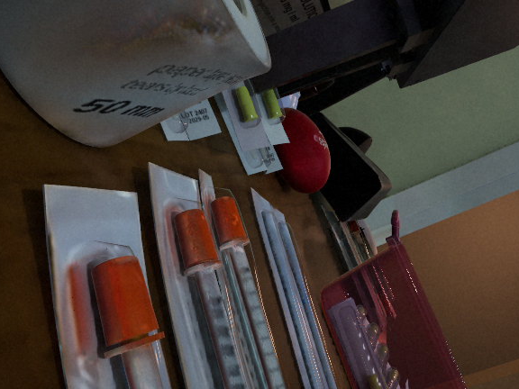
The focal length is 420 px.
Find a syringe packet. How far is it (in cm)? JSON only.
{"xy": [207, 355], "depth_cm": 12.8}
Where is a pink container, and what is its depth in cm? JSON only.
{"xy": [384, 307], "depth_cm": 28.0}
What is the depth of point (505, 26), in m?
0.218
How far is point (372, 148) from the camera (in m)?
1.062
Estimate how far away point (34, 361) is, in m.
0.082
